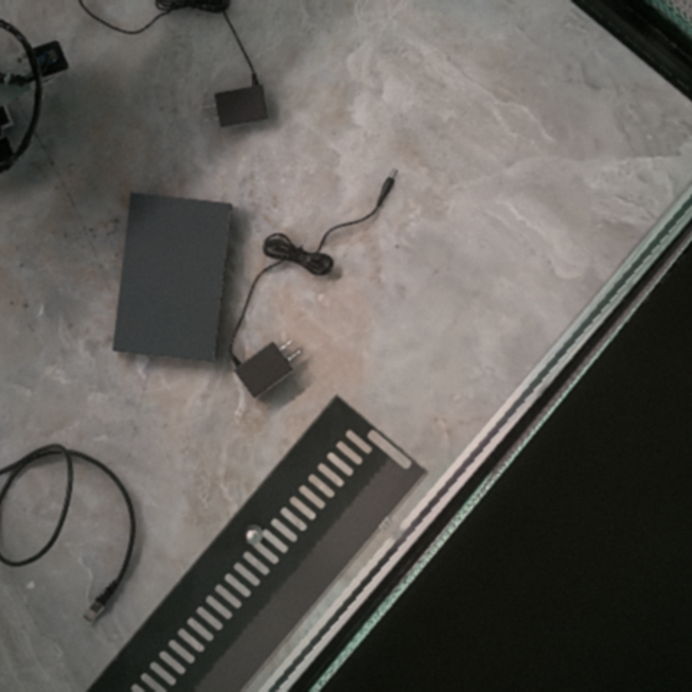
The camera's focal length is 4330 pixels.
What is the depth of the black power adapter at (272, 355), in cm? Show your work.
Actual size ≈ 6.4 cm
Opposite edges: (240, 379), (292, 341)
Size in the image = √((292 − 240)² + (379 − 341)²) = 64 px
Depth = focal length × actual size ÷ size in the image = 4330 × 6.4 ÷ 64 = 433.0 cm
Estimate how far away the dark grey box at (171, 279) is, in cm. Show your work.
Actual size ≈ 15.9 cm
Opposite edges: (163, 357), (181, 197)
Size in the image = √((181 − 163)² + (357 − 197)²) = 161 px
Depth = focal length × actual size ÷ size in the image = 4330 × 15.9 ÷ 161 = 427.6 cm
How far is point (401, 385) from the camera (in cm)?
430.1
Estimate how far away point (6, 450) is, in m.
4.31
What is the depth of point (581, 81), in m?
4.31
